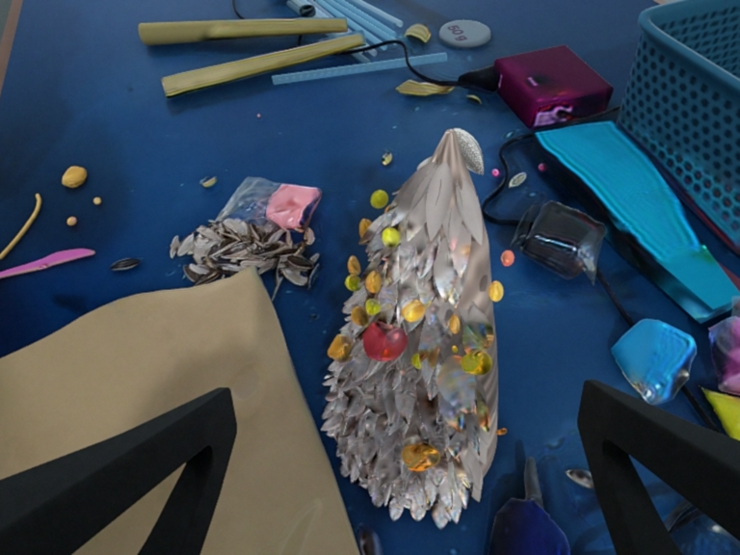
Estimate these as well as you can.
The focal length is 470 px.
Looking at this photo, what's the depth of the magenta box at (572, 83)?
44.6 centimetres

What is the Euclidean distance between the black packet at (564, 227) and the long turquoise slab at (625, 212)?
5.9 centimetres

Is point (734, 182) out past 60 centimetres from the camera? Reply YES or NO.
NO

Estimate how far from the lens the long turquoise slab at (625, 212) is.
35.1 centimetres

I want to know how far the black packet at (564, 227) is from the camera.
33.8 centimetres

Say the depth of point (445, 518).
24.9 centimetres

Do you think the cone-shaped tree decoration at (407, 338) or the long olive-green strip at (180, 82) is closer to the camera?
the cone-shaped tree decoration

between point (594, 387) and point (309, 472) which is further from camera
point (309, 472)

